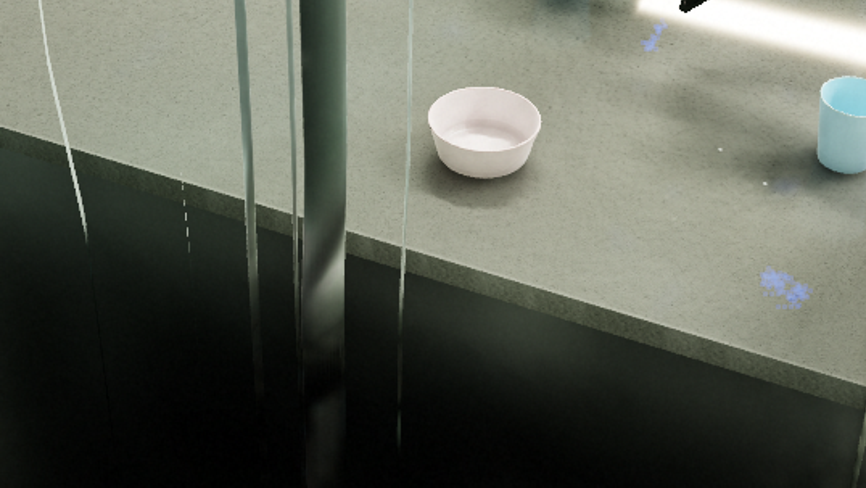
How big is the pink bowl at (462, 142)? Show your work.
True size ≈ 12.0 cm
Edges: (431, 132), (537, 132)
Size in the image = 537 − 431 = 106 px
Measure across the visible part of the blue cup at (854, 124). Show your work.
True size ≈ 10.7 cm
Edges: (852, 173), (857, 77)
Size in the image = √((857 − 852)² + (173 − 77)²) = 96 px
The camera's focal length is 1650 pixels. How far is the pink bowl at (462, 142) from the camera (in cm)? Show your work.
Depth = focal length × true size ÷ size in the image = 1650 × 12.0 ÷ 106 = 186.8 cm
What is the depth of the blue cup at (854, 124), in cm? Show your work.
Depth = focal length × true size ÷ size in the image = 1650 × 10.7 ÷ 96 = 183.9 cm
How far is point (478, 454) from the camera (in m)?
1.836
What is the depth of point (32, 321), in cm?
200.6
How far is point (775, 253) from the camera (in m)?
1.700
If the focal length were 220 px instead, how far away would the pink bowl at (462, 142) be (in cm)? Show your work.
Depth = focal length × true size ÷ size in the image = 220 × 12.0 ÷ 106 = 24.9 cm
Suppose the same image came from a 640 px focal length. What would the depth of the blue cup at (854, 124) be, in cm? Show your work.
Depth = focal length × true size ÷ size in the image = 640 × 10.7 ÷ 96 = 71.3 cm
